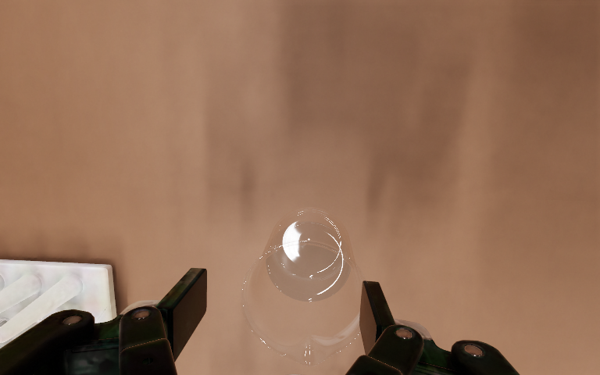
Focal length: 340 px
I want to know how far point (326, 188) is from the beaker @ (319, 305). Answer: 0.069m
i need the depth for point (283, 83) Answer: 0.203m
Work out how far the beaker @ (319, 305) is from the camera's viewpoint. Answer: 0.191m
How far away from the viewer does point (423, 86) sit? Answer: 0.199m
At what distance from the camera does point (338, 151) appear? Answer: 0.209m
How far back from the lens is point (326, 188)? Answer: 0.214m
